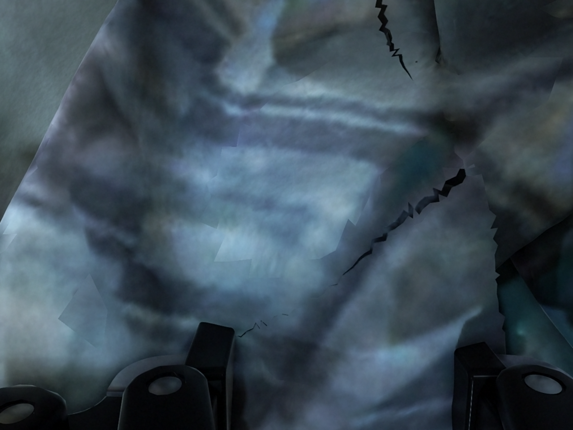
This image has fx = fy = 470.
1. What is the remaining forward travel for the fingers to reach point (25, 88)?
2.6 in
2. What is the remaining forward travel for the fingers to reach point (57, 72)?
2.8 in
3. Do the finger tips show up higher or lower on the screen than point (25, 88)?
lower
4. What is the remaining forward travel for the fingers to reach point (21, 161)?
3.3 in
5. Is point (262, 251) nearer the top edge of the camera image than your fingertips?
yes
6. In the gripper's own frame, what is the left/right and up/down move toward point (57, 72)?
3.6 in left, then 2.6 in up
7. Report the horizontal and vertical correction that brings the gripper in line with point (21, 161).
4.6 in left, then 1.2 in up
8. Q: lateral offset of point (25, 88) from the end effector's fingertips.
4.0 in left
